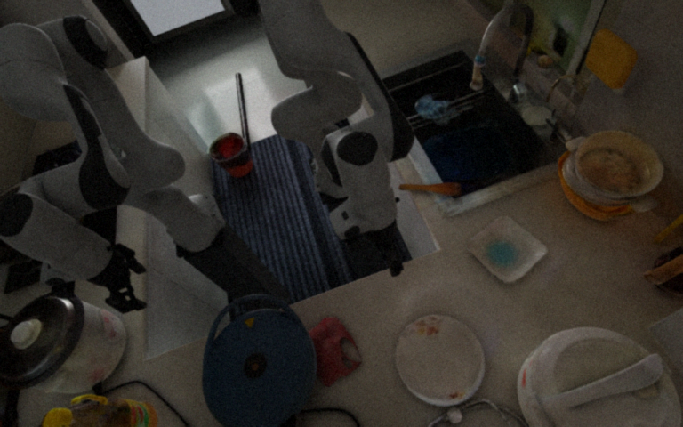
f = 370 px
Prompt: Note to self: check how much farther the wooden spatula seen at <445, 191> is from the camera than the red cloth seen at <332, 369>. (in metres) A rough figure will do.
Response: 0.23 m

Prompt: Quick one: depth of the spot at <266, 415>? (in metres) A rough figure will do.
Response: 0.87 m

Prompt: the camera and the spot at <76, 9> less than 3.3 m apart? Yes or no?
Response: Yes

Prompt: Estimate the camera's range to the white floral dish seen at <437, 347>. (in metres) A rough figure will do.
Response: 0.95 m

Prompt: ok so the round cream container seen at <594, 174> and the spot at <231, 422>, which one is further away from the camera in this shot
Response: The round cream container seen at <594, 174>

